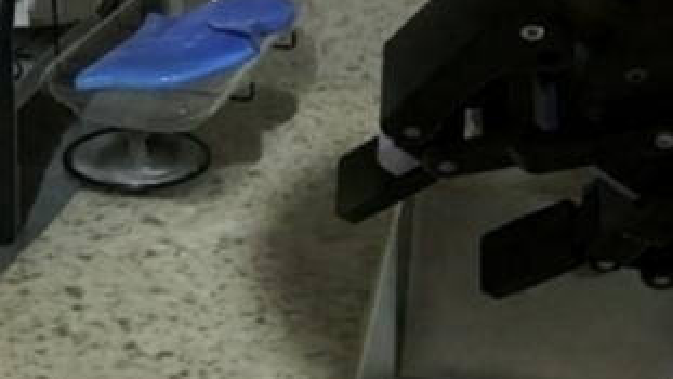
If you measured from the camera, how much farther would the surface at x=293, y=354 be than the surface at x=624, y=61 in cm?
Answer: The surface at x=293, y=354 is farther by 23.3 centimetres.
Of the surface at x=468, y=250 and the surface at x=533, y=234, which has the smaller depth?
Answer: The surface at x=533, y=234 is closer to the camera.
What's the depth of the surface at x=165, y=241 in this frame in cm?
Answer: Maybe 59.8 centimetres.
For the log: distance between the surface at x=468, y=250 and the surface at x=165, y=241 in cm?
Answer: Best guess: 20.2 centimetres.
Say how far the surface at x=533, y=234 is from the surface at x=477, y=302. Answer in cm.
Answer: Just about 35.9 centimetres.
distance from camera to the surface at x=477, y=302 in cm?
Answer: Around 73.1 centimetres.
